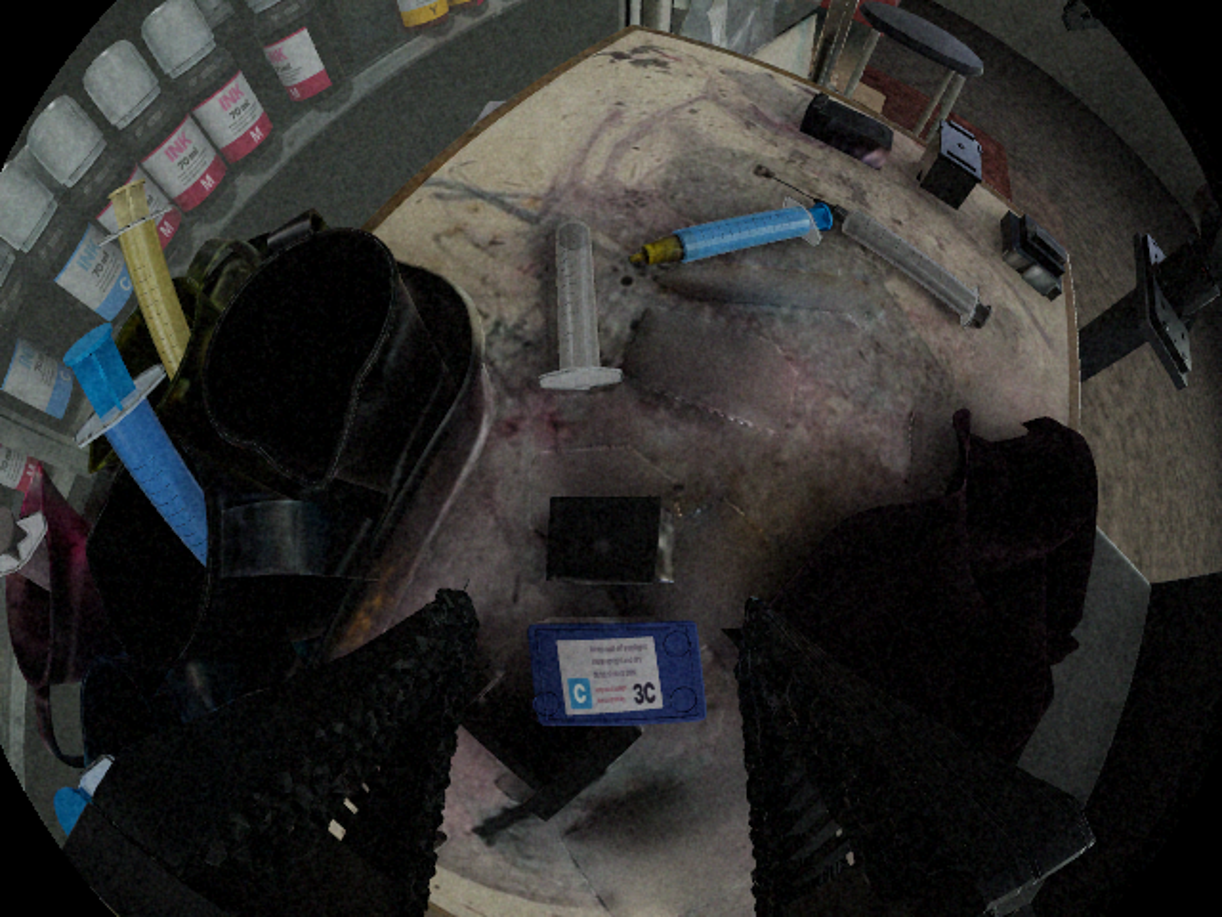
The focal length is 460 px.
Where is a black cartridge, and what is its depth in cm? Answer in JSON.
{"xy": [640, 528], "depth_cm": 13.1}
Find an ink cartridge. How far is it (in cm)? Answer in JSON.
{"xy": [634, 650], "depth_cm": 11.0}
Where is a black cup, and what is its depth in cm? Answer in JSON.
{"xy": [348, 323], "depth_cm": 13.8}
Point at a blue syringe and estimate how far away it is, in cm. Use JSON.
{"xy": [100, 377], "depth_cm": 5.8}
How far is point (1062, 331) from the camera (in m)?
0.187
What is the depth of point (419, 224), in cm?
20.2
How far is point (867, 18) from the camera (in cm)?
69.7
